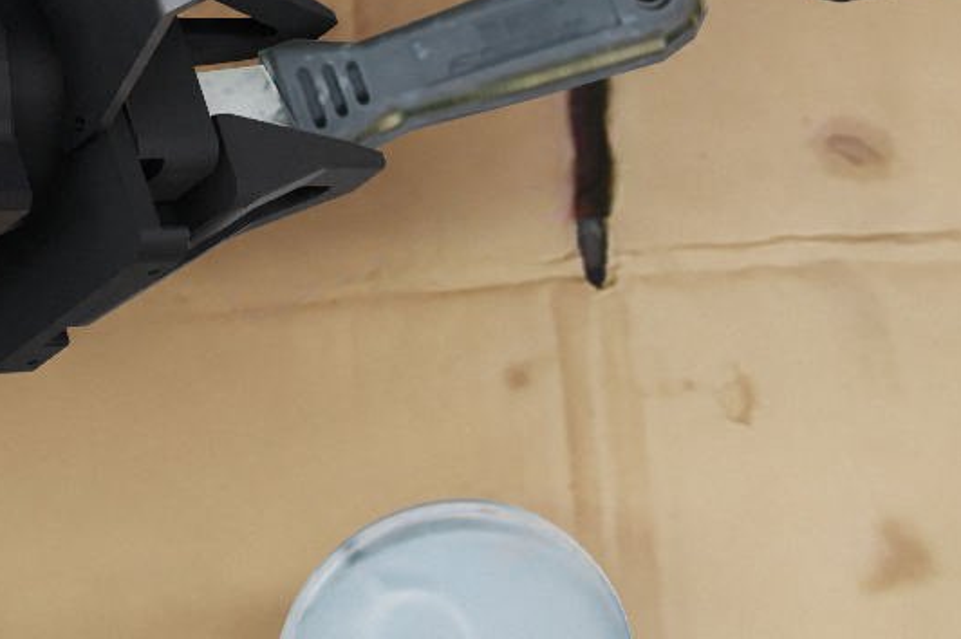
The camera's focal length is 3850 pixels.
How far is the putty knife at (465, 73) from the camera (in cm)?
89.1
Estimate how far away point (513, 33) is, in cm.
88.4
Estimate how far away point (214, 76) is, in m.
0.885
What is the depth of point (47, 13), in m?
0.792
